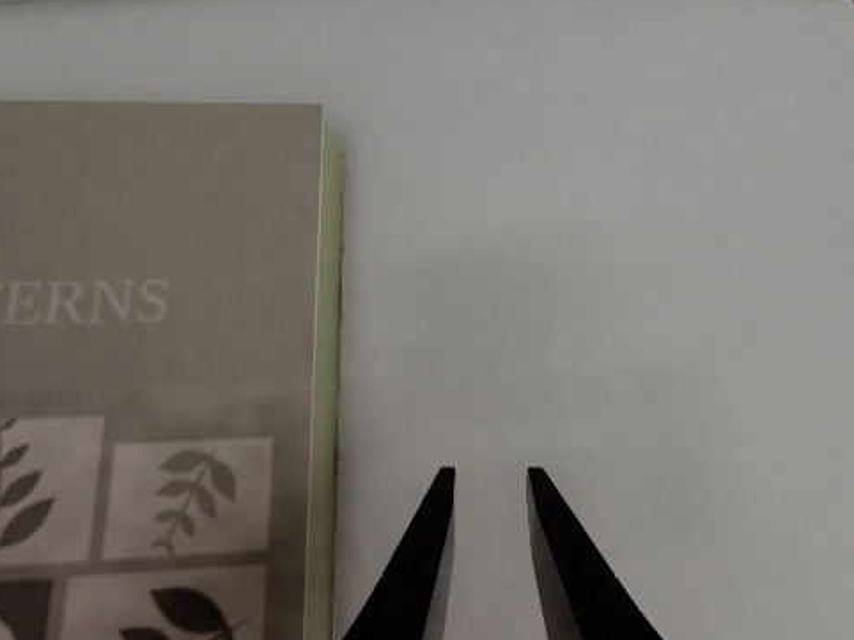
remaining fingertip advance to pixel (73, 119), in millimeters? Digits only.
65
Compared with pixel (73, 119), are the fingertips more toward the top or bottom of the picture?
bottom
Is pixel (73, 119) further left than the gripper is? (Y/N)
Y
